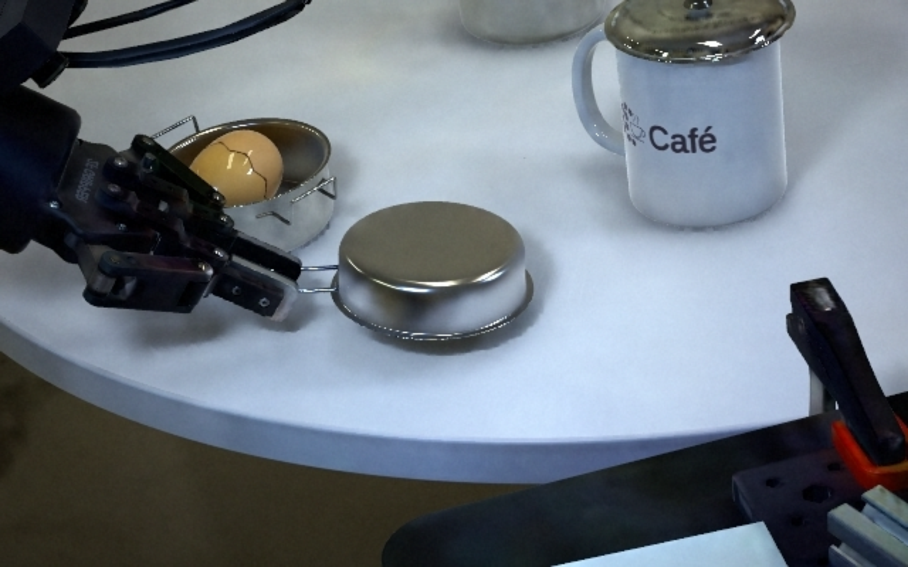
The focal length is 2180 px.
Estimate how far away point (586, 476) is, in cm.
87.7
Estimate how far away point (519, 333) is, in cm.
105.0
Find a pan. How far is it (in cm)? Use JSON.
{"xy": [444, 282], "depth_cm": 101.3}
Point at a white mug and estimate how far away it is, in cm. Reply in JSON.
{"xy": [695, 114], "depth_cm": 107.4}
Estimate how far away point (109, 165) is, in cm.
103.8
